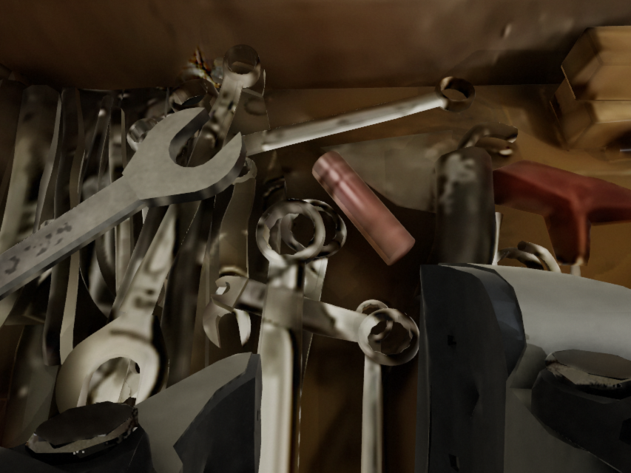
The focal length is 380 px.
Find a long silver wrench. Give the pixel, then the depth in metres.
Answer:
(285, 374), 0.146 metres

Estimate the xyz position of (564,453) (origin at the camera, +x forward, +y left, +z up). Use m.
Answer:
(0.028, -0.019, -0.016)

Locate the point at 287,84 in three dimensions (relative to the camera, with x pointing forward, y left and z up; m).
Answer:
(0.268, 0.019, 0.107)

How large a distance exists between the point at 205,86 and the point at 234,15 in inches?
1.81

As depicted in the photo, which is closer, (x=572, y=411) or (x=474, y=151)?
(x=572, y=411)

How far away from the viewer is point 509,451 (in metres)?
0.037

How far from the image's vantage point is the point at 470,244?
6.57 inches

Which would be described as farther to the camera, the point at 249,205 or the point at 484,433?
the point at 249,205

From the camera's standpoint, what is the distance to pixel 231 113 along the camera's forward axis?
7.88 inches

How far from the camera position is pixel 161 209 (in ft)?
0.614

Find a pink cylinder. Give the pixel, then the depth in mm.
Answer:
[354,202], 189 mm

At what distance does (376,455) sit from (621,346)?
0.139 m

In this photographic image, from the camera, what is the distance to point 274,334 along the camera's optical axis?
0.151 metres

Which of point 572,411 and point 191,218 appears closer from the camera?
point 572,411

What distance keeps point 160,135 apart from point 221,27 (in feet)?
0.315

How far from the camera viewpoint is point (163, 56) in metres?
0.252

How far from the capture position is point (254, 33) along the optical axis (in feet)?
0.779

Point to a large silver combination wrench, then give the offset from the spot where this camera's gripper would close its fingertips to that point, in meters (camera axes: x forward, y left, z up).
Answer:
[159, 188], offset (0.088, 0.073, 0.055)

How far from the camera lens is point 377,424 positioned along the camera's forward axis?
0.158 meters

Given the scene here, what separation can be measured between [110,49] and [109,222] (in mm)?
144
